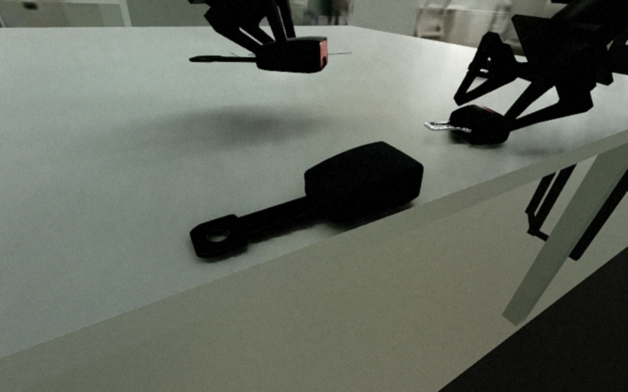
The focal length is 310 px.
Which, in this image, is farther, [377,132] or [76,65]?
[76,65]

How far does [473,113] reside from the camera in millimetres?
335

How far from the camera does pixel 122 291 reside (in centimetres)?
15.7

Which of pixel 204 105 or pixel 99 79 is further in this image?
pixel 99 79

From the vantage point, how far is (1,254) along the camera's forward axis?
17.4 cm

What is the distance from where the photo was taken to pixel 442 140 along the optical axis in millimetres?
341

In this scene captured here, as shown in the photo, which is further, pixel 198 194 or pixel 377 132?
pixel 377 132

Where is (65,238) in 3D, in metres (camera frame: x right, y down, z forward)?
(-0.149, 0.026, 0.187)

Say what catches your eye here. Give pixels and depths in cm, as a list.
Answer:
- black belt extender (471, 122): 32.6 cm
- black seat belt buckle (331, 189): 20.1 cm

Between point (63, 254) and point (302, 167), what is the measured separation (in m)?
0.175

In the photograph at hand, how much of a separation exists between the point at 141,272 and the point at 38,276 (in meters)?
0.051

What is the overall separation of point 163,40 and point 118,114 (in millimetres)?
608

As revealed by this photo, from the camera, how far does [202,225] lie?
195 millimetres

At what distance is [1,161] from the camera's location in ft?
0.857

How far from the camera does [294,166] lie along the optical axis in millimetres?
277

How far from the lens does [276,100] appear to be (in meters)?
0.435

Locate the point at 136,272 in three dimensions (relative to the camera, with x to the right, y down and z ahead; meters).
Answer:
(-0.095, 0.041, 0.168)

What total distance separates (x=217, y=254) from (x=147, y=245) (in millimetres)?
45
